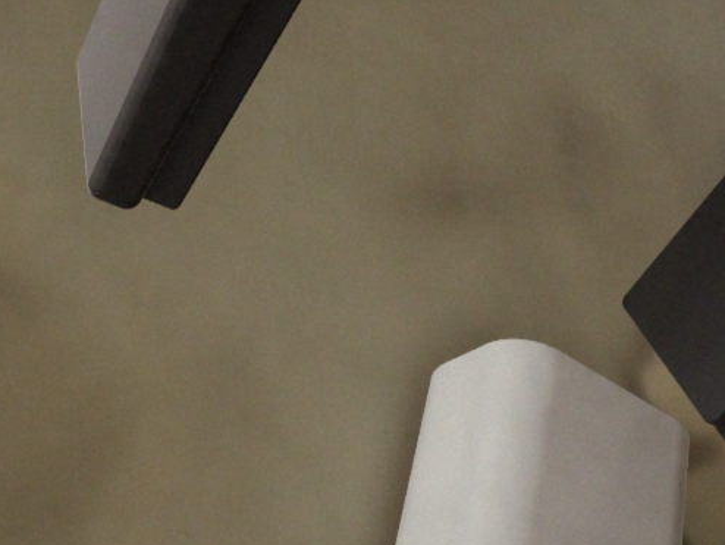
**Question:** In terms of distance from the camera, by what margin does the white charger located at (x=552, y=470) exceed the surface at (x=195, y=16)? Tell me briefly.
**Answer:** 8.3cm behind.

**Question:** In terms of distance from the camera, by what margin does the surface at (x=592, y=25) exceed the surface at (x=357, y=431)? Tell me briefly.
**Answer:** 7.8cm behind.

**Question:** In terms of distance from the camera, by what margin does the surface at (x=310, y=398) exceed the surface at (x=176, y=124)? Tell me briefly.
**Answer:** 9.2cm behind.

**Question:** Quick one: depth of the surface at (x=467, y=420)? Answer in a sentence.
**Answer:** The depth is 16.5cm.

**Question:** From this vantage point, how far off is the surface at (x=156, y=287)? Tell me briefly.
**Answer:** Roughly 16.3cm from the viewpoint.

